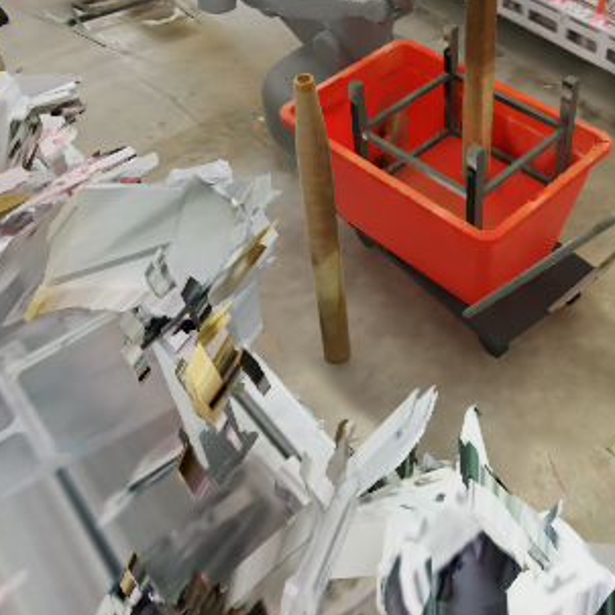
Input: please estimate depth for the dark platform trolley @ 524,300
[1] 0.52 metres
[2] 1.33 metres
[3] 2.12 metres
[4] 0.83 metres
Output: [3] 2.12 metres
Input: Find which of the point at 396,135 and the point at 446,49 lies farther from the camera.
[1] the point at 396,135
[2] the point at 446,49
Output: [1] the point at 396,135
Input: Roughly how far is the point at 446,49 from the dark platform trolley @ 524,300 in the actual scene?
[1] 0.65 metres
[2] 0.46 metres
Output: [1] 0.65 metres
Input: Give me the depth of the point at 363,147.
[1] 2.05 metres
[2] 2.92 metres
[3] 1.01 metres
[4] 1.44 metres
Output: [1] 2.05 metres
